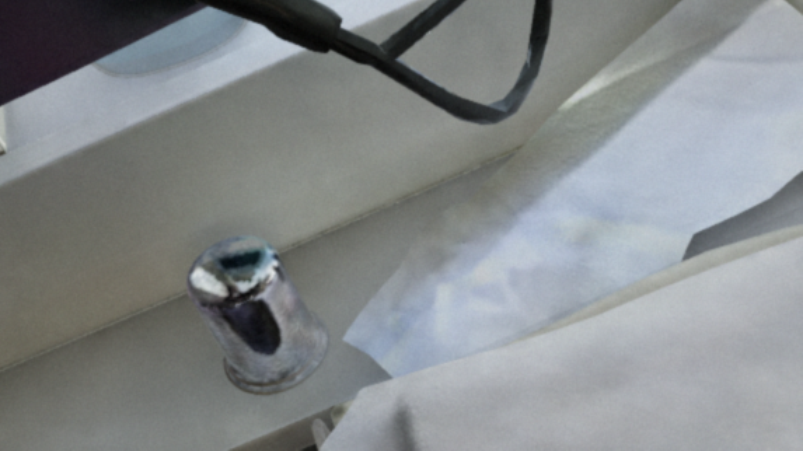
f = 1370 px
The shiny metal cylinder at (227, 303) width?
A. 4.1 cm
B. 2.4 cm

A.

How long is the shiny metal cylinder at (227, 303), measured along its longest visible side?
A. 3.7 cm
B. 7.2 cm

B.

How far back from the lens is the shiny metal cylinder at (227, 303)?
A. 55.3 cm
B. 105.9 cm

A.

